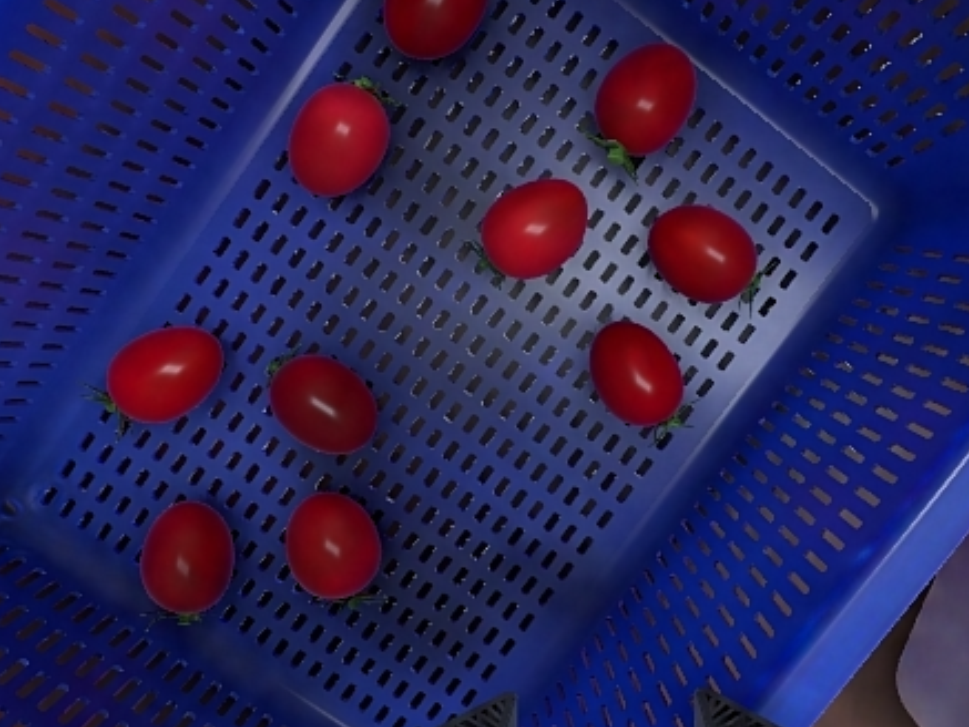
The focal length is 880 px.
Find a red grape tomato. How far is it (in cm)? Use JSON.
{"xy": [349, 561], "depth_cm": 28.7}
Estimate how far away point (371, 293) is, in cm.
30.3
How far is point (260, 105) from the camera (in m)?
0.291
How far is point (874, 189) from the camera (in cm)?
30.4
